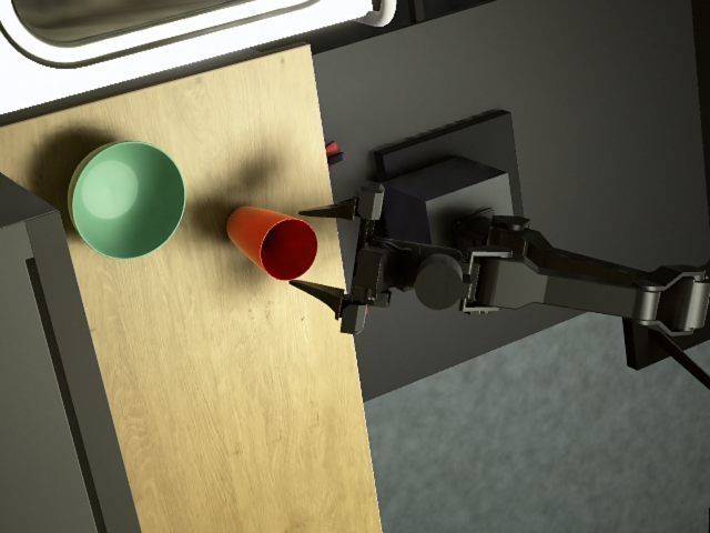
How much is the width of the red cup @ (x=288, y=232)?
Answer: Measured across, the red cup @ (x=288, y=232) comes to 0.07 metres.
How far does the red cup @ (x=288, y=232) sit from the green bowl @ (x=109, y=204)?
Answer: The real-world distance between the green bowl @ (x=109, y=204) and the red cup @ (x=288, y=232) is approximately 0.23 metres.
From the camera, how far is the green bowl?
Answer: The distance between the lens and the green bowl is 2.01 metres.
